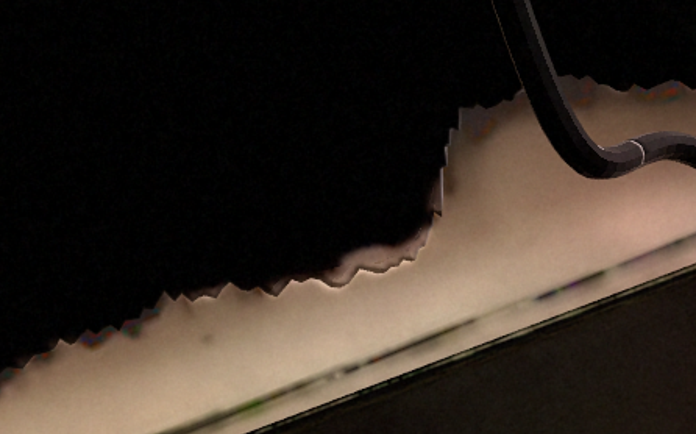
Prompt: Looking at this photo, what's the depth of the black mouse cable at (514, 21)?
Response: 10.0 centimeters

Prompt: ok so point (286, 231) and point (10, 5), which one is further away from the camera in this shot
Response: Point (286, 231)

Prompt: What's the straight distance from the black mouse cable at (514, 21) over to point (158, 217)?
Response: 7.2 centimeters

Prompt: I'd like the distance from the camera to point (590, 369).
Response: 14.1 centimeters

Prompt: Depth estimate for point (158, 217), please.
Response: 14.1 centimeters

Prompt: I'd like the distance from the camera to point (139, 361).
Response: 14.8 centimeters

